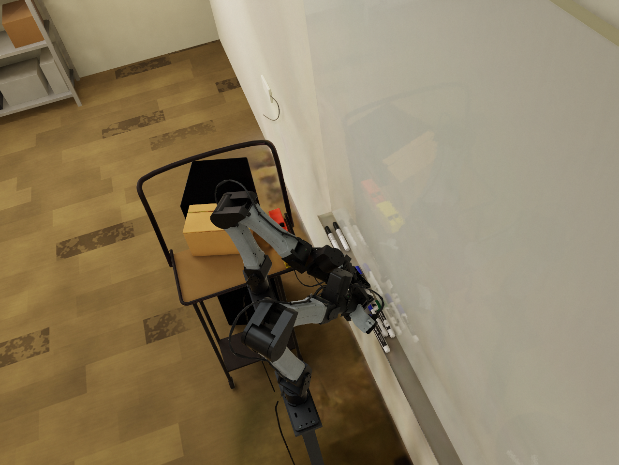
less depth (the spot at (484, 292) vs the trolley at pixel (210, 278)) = the spot at (484, 292)
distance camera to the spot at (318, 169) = 2.2 metres
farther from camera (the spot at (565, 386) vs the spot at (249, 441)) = the spot at (249, 441)
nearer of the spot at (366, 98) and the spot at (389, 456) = the spot at (366, 98)
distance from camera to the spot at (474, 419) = 1.2 metres
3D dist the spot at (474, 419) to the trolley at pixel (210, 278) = 1.1 metres
